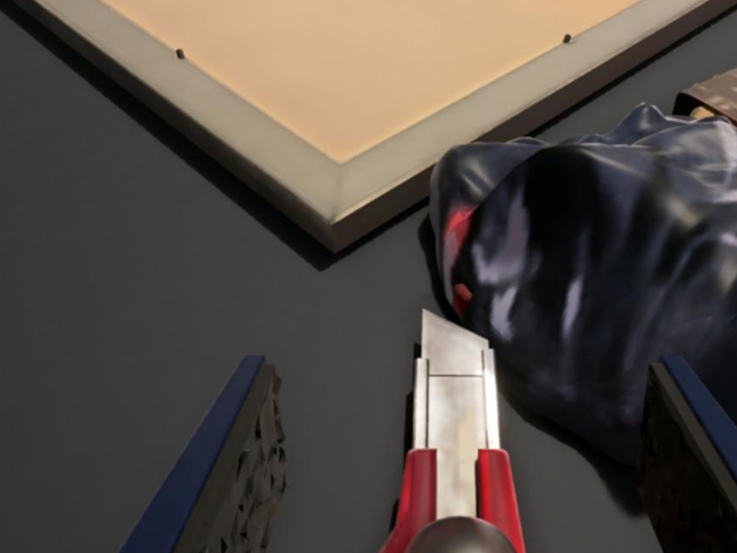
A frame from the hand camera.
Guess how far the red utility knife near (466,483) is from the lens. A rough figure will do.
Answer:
About 0.15 meters
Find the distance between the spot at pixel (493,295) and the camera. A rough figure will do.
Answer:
About 0.18 meters
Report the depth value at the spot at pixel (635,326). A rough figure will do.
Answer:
About 0.16 meters
